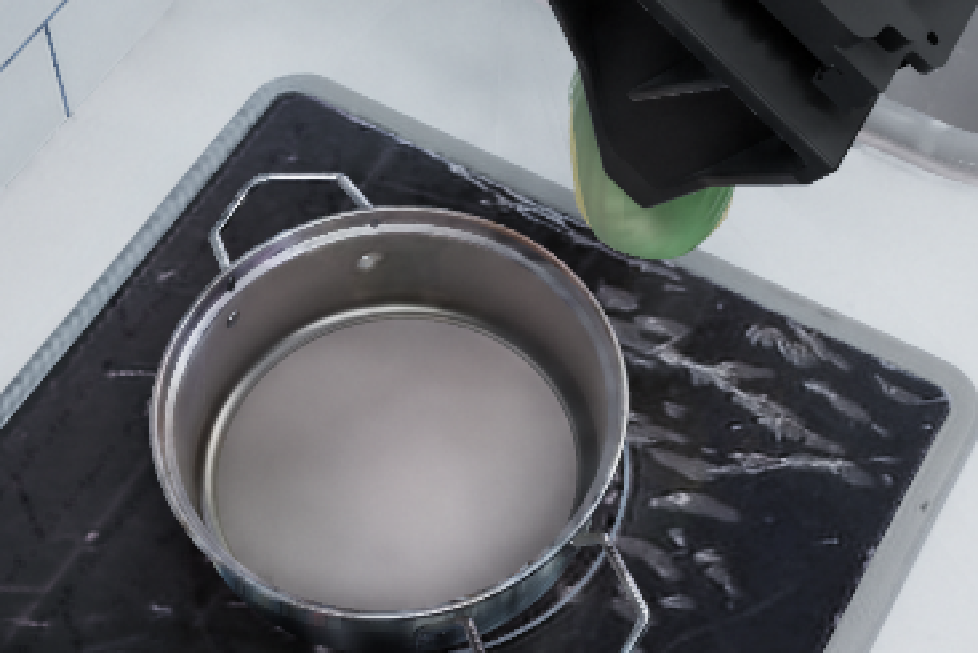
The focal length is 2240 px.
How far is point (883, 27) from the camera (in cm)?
36.7
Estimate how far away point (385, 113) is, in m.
0.56
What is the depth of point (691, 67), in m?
0.40
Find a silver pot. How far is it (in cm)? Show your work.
Pixel: (361, 366)
Edge pixels: (162, 355), (604, 496)
Size in the image = √((604 - 162)² + (496 - 355)²) = 464 px
Actual size ≈ 9.9 cm
Distance = focal length · actual size / size in the image = 2240 · 9.9 / 464 = 47.8 cm
